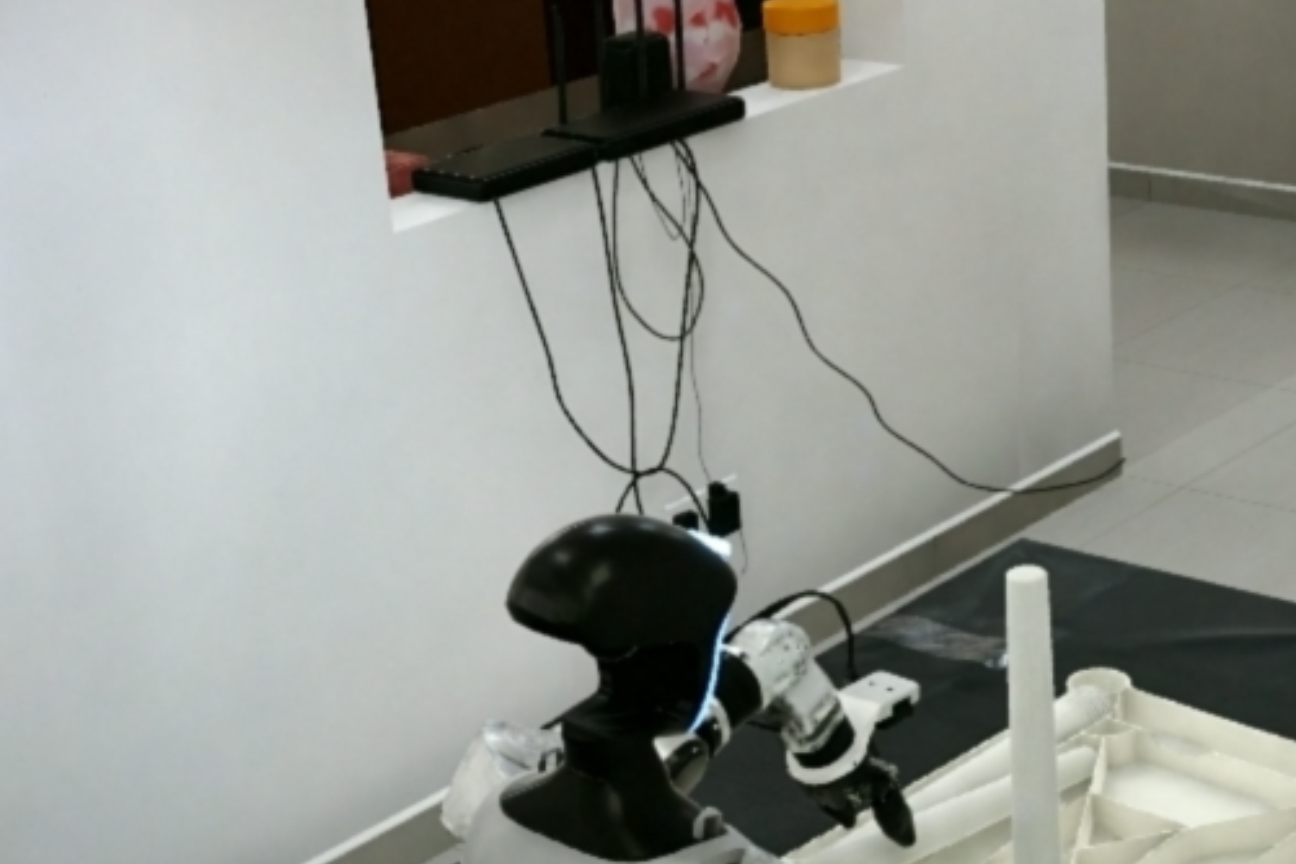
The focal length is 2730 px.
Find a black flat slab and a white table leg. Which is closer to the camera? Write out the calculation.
Black flat slab: at (523, 169), depth ≈ 391.8 cm
White table leg: at (1028, 821), depth ≈ 191.9 cm
Depths: 191.9 < 391.8
Closer to the camera: white table leg
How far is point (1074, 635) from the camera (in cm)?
279.5
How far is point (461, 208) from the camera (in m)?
3.865
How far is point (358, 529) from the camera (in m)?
3.817
